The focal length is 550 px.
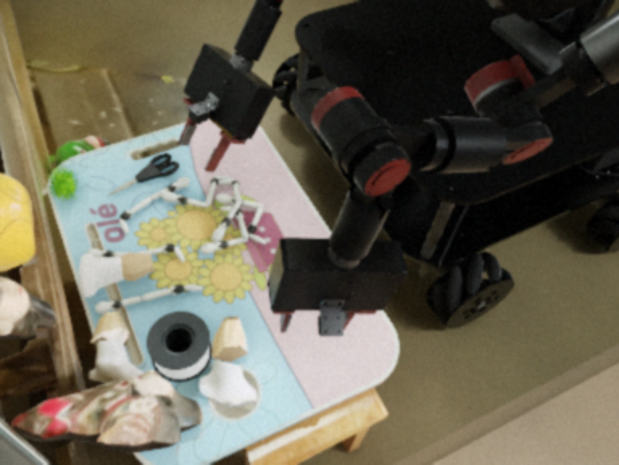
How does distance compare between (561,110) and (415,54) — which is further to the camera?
(415,54)

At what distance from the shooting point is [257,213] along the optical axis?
926mm

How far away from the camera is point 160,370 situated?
75.1cm

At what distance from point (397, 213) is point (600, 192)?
1.362 feet

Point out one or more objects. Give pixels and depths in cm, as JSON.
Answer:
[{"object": "spool", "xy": [181, 331], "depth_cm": 76.5}]

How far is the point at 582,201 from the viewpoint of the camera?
112.1cm

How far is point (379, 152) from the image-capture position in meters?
0.486

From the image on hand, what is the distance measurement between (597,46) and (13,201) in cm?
75.9

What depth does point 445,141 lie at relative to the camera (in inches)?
22.04

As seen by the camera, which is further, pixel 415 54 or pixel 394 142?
pixel 415 54

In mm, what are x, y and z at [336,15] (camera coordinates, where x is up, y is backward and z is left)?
(446, -1146, -54)

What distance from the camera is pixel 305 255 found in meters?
0.600

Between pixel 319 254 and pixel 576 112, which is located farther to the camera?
pixel 576 112

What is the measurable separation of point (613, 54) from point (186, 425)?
2.127 ft

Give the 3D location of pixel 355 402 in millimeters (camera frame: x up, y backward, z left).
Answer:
(-239, -785, -64)

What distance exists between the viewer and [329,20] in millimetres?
1134

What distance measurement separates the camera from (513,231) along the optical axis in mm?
1062

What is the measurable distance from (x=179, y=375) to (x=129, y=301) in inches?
5.75
